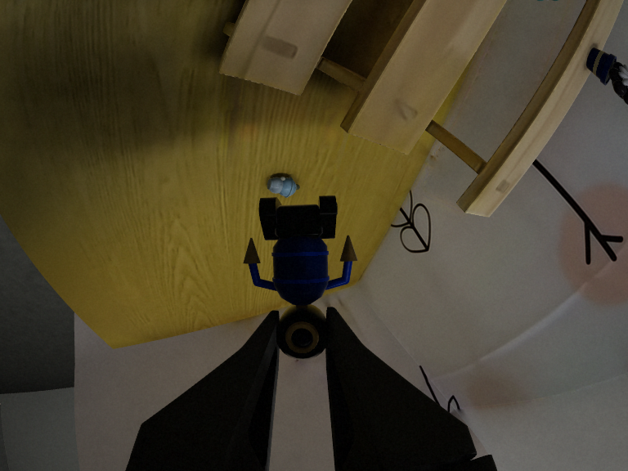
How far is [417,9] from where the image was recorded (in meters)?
0.10

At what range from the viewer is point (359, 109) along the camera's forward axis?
13.8 centimetres

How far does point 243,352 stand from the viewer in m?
0.07

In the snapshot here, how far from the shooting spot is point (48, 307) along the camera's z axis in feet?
3.46

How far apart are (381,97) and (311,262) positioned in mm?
101

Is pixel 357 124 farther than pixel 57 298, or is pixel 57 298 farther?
pixel 57 298

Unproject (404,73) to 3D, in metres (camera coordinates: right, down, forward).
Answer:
(0.050, -0.089, 0.127)

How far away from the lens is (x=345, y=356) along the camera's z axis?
6.8cm

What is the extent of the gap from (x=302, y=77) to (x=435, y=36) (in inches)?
3.57

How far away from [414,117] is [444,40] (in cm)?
5.5

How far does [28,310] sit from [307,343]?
78.26 inches

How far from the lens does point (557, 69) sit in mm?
94

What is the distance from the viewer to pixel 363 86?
134 millimetres

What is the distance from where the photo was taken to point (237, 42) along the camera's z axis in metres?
0.13

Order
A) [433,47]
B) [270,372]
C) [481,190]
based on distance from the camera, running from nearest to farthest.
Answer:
1. [270,372]
2. [433,47]
3. [481,190]

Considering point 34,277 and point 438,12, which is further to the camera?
point 34,277

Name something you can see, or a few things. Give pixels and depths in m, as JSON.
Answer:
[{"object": "toy character", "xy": [311, 334], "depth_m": 0.096}, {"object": "small light blue figurine", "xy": [285, 190], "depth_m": 0.281}]

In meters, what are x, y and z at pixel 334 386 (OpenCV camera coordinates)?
(0.007, 0.054, 0.089)
